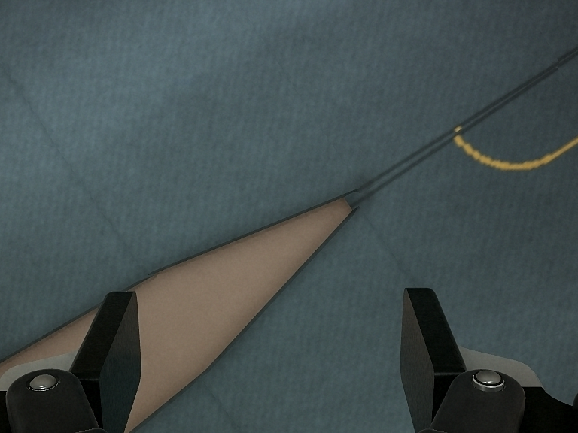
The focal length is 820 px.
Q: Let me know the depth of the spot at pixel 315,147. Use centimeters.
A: Approx. 28.3 cm
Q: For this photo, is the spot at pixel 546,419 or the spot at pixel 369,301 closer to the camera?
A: The spot at pixel 546,419
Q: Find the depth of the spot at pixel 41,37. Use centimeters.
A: Approx. 28.5 cm
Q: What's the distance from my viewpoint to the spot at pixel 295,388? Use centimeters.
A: Approx. 29.5 cm
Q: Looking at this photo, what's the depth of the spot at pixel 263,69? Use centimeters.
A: Approx. 28.1 cm
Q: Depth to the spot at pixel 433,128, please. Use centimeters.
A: Approx. 28.0 cm
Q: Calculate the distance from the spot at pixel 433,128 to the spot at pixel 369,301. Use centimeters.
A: Approx. 6.4 cm
